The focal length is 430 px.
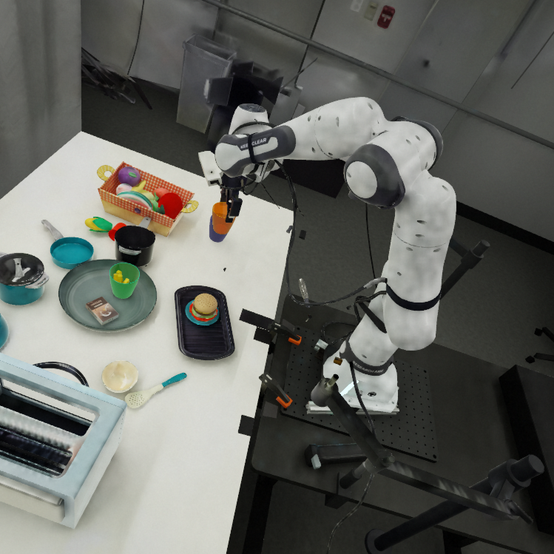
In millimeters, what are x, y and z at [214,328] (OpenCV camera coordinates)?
(-181, 149, 1233)

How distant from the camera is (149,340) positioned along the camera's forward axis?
1.141m

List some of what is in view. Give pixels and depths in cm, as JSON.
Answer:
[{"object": "toy hamburger", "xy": [201, 309], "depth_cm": 119.1}, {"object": "small teal frying pan", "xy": [61, 251], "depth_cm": 124.5}, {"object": "light blue toaster", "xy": [58, 435], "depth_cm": 74.1}, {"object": "small cream bowl", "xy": [124, 379], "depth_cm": 104.1}, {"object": "black grill tray", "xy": [210, 345], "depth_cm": 118.7}, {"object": "orange cup", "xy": [218, 224], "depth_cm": 130.3}]

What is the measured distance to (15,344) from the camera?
1.017 m

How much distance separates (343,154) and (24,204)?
1.030m

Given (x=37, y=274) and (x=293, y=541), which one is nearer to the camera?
(x=37, y=274)

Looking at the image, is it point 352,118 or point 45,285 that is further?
point 45,285

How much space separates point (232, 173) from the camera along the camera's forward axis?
1.022 m

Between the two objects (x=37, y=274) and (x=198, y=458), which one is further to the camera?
(x=37, y=274)

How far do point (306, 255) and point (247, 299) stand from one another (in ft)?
5.141

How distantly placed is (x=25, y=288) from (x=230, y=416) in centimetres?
59.2

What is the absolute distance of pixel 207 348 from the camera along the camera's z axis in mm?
1180

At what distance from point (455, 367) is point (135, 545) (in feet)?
3.567

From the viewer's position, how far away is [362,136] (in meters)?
0.792

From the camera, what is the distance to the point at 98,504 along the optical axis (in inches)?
33.50

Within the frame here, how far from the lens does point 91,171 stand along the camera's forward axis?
153.6cm

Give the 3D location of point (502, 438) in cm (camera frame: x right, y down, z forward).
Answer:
(68.2, 48.7, 128.8)

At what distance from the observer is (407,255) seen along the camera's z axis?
82.9 centimetres
